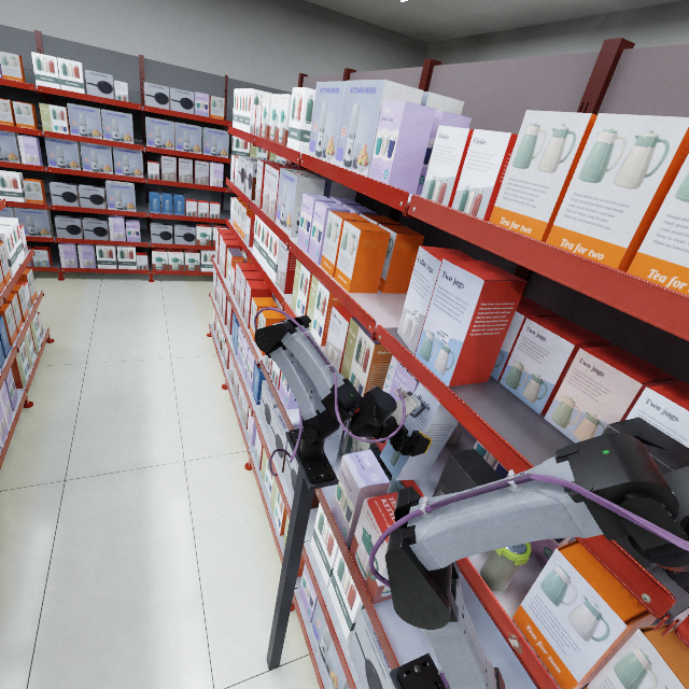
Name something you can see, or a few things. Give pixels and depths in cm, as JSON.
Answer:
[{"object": "jug box", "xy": [455, 352], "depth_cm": 93.3}, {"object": "tall box", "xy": [421, 269], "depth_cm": 105.7}]

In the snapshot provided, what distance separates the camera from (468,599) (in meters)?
1.190

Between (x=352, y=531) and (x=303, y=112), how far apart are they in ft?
5.486

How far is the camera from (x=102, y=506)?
2.077 meters

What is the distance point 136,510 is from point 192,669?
0.829 m

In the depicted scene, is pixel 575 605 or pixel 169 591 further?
pixel 169 591

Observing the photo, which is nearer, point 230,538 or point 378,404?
point 378,404

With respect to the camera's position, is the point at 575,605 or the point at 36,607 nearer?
the point at 575,605

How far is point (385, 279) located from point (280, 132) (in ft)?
3.637

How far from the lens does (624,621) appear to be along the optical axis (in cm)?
61.7

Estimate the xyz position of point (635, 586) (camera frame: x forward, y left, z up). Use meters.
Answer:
(0.579, -0.419, -0.347)

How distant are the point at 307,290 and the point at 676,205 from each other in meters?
1.398

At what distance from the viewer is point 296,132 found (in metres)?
1.825

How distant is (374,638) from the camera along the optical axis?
1148 mm

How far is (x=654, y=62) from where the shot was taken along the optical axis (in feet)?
3.236

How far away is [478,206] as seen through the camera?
0.857m

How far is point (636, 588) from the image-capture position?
1.896 feet

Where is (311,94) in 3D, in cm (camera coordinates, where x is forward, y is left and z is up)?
(172.6, 14.1, 107.3)
